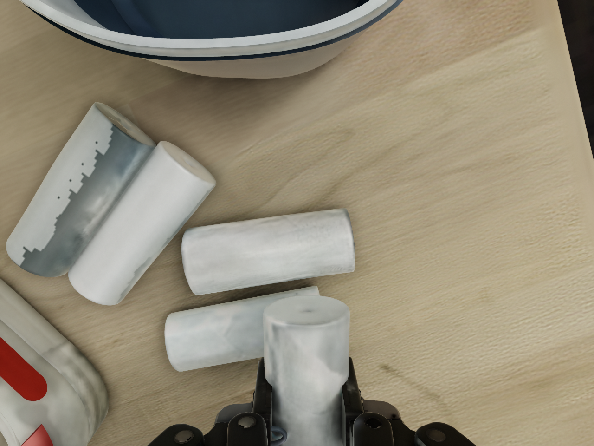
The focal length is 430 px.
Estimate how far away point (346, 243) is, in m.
0.199
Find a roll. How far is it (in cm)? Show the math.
Location: (322, 240)
Endpoints: (182, 263), (354, 238)
Size in the image = √((354 - 182)² + (263 - 238)²) = 174 px
Actual size ≈ 8.0 cm
Depth = focal length × actual size / size in the image = 430 × 8.0 / 174 = 19.8 cm
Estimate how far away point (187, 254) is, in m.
0.198
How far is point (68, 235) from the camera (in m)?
0.196
